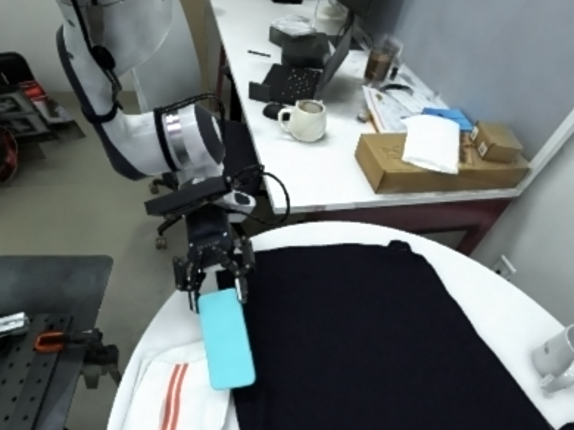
Say the depth of the white china mug at pixel (567, 358). Measure in meters.
Roughly 0.593 m from the viewpoint.

Who is nearer to the camera, the phone at pixel (230, 360) or the large brown cardboard box at pixel (396, 180)?
The phone.

Can I get the width of the phone at pixel (230, 360) (meters)?
About 0.068 m across.

What's the as-the-crow-flies distance from the large brown cardboard box at pixel (396, 180) to the phone at pixel (230, 360) (meters)?
That's roughly 0.669 m.

What's the camera depth reading for the white folded cloth (meters)?
It's roughly 0.539 m from the lens.

Find the real distance, not the image one, between the white paper packet at pixel (429, 146) and the laptop at pixel (283, 80). Measure in meters.
That's roughly 0.658 m.

